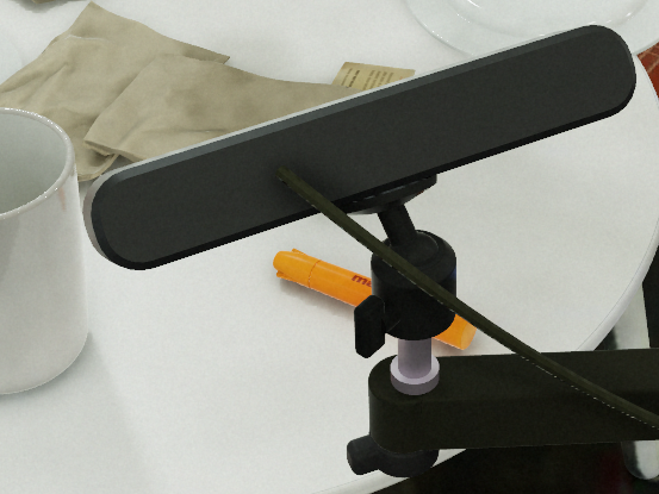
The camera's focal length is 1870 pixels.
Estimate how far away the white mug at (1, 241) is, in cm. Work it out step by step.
True size ≈ 14.4 cm
Edge pixels: (1, 107), (1, 393)
Size in pixels = 393 - 107 = 286 px
Distance = focal length * true size / size in pixels = 1870 * 14.4 / 286 = 94.2 cm
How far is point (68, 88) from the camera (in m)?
1.154
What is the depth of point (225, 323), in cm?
100.3
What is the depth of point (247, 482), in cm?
91.4
